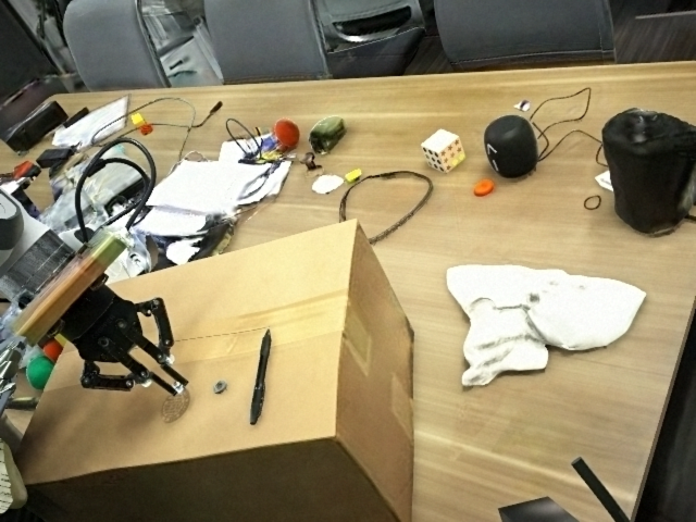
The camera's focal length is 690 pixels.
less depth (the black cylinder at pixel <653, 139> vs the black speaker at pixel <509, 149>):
The black cylinder
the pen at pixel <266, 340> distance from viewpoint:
0.86 m
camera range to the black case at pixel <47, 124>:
2.39 m
